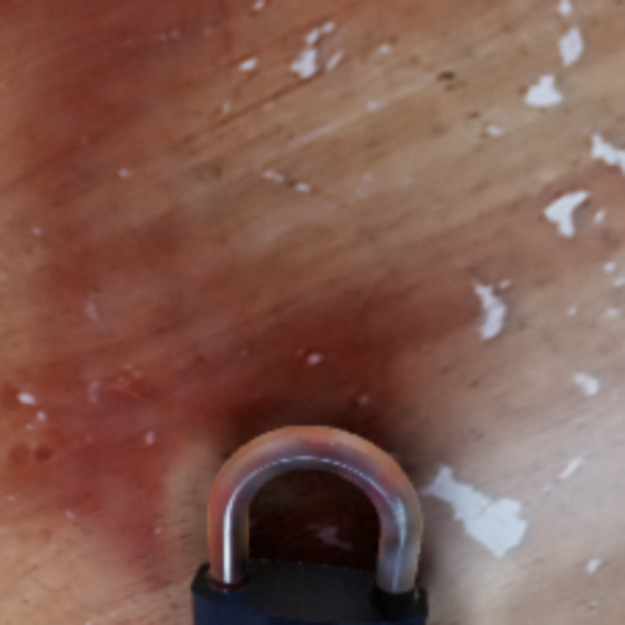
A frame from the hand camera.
### Determine whether the point at 175,595 or the point at 385,471 is closer to the camera.
The point at 385,471

### i need the depth for the point at 510,120
Report lengths in centimetres.
8 centimeters

### What's the length of the vector from the point at 17,488 to the point at 607,593 in centimetres?
11 centimeters

### How far does the point at 17,488 lie from the point of view of this shot in centimetres?
11 centimeters

